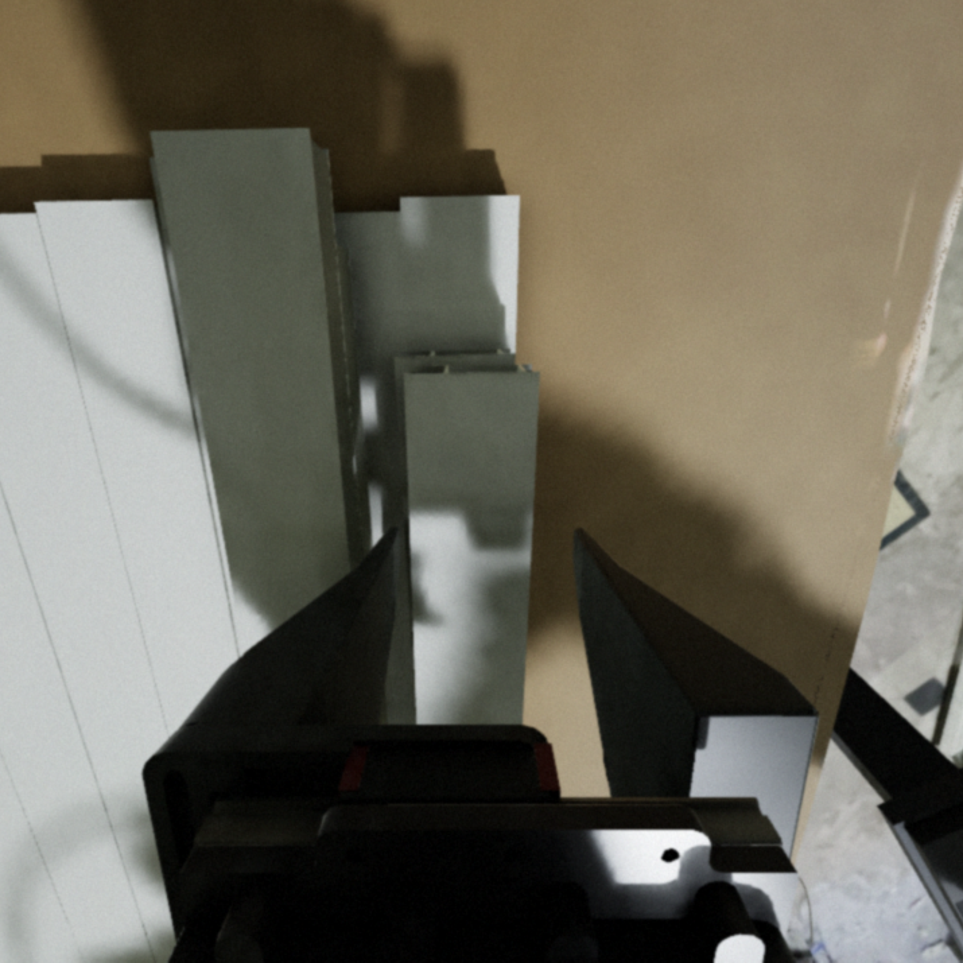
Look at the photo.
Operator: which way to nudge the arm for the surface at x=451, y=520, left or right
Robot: The surface at x=451, y=520? left.
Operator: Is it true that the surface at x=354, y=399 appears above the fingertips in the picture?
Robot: Yes.
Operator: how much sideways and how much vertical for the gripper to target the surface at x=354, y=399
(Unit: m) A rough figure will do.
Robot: Slide 0.05 meters to the left and 0.05 meters up.
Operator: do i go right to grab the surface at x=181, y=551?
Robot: No
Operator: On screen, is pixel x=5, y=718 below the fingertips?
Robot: Yes.
